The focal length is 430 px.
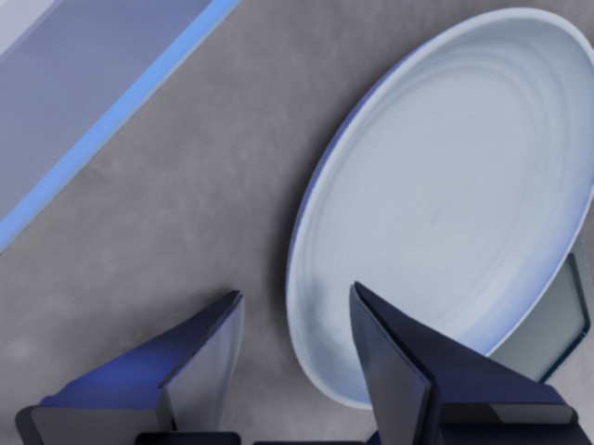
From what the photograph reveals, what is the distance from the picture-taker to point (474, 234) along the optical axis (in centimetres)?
24.4

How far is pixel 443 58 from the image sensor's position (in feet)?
0.576

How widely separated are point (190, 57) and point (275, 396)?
0.549ft

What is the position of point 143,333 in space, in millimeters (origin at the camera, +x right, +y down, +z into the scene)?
(-60, 43, 167)

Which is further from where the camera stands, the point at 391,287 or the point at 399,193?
the point at 391,287

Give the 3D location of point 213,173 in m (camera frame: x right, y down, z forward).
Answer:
(-0.030, -0.018, 0.155)

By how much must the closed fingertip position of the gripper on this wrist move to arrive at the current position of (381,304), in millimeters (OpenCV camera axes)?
(28, -1, -26)

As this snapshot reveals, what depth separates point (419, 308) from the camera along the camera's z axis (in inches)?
9.72

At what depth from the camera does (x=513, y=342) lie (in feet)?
1.068

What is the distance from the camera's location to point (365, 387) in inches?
8.80

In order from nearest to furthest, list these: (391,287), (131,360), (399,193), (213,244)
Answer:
(131,360)
(213,244)
(399,193)
(391,287)

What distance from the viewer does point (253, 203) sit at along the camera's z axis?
16.8cm

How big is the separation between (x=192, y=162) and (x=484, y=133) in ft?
0.483

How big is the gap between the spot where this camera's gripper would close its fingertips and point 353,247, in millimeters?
45

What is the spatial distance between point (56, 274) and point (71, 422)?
68mm

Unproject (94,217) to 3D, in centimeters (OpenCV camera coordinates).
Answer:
(-6.6, -0.2, 14.0)

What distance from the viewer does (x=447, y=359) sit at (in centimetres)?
10.3

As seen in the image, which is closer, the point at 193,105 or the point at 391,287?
the point at 193,105

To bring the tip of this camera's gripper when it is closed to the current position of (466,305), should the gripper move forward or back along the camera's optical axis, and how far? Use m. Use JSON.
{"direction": "forward", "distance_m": 0.102}

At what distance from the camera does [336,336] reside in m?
0.217

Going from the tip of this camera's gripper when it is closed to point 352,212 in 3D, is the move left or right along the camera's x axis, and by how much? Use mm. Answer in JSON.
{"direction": "right", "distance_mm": 25}

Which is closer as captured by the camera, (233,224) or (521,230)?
(233,224)

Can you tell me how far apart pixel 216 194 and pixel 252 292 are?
0.165 ft

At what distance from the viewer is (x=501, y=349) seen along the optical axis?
320 mm

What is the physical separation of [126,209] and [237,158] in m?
0.042

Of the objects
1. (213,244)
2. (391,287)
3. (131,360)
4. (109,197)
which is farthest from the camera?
(391,287)
